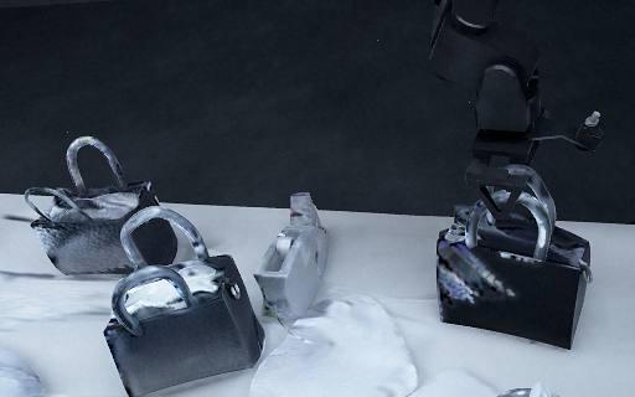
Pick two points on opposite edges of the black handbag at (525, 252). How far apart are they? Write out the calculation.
Physical size ≈ 20.0 cm
Edges: (439, 234), (589, 266)
Apparent size = √((589 - 439)² + (266 - 234)²) = 153 px
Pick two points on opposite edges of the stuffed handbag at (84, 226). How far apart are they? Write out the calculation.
Physical size ≈ 19.3 cm
Edges: (51, 261), (126, 183)
Apparent size = √((126 - 51)² + (261 - 183)²) = 108 px
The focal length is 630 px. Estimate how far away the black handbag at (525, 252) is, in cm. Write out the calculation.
Distance from the camera = focal length × physical size / apparent size = 630 × 20.0 / 153 = 82.4 cm
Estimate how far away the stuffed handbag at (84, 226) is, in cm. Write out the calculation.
Distance from the camera = focal length × physical size / apparent size = 630 × 19.3 / 108 = 112.6 cm
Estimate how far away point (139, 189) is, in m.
1.12
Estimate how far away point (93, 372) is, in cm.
97.5
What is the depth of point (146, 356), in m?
0.88
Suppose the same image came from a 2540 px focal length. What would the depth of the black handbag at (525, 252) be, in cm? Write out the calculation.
Distance from the camera = focal length × physical size / apparent size = 2540 × 20.0 / 153 = 332.0 cm
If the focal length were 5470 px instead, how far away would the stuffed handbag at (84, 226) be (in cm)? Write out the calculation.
Distance from the camera = focal length × physical size / apparent size = 5470 × 19.3 / 108 = 977.5 cm
